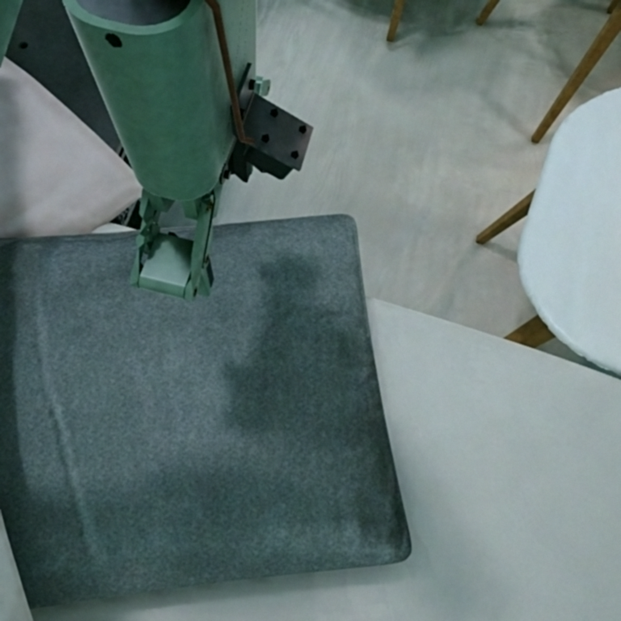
Camera-to-surface at <535, 149> range? Measure in cm. Return JSON. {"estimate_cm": 124.5}
Which is nearer in depth, the surface at <64, 304> or the surface at <361, 60>? Return JSON. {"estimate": "surface at <64, 304>"}
The surface at <233, 46> — depth? Measure in cm. Return JSON. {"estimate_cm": 21.6}
How far from the camera would you say the surface at <454, 40> is? Measure in cm. Return JSON. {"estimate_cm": 135.5}
What depth would a depth sensor at the camera report for the surface at <81, 398>? Measure in cm. Return JSON. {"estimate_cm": 40.1}
Depth reading at the surface at <372, 160>? Measure in cm. Return JSON. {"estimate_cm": 118.5}
Estimate the true distance between the surface at <361, 60> and the surface at <233, 46>. Measure in cm. Return JSON. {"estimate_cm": 120.1}
